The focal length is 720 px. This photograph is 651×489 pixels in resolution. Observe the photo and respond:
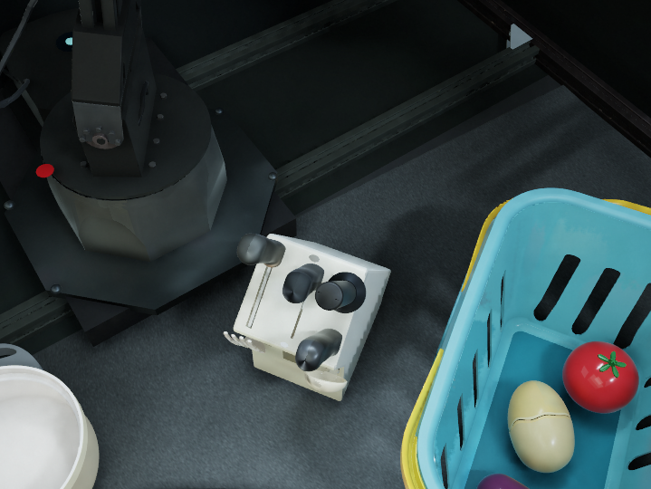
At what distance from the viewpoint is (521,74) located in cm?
73.3

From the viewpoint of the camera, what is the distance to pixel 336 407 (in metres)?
0.533

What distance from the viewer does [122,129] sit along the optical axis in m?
0.464

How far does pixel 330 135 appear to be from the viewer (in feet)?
2.239

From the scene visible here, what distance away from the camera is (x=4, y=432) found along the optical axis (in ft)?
1.684

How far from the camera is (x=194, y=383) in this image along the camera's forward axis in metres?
0.541

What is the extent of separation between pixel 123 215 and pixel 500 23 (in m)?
0.458

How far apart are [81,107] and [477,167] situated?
1.196 feet

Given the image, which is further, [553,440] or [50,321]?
[50,321]

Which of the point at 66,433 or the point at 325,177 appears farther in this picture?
the point at 325,177

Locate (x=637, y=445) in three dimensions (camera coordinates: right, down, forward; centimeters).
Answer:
(21.8, 14.0, 50.5)

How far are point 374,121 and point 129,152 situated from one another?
260mm

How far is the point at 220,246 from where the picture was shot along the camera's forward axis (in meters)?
0.561

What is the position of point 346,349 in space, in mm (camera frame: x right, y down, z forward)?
(13, 67, 459)

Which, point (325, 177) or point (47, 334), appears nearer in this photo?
point (47, 334)

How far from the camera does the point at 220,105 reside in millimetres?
700

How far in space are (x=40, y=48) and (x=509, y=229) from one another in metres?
0.420
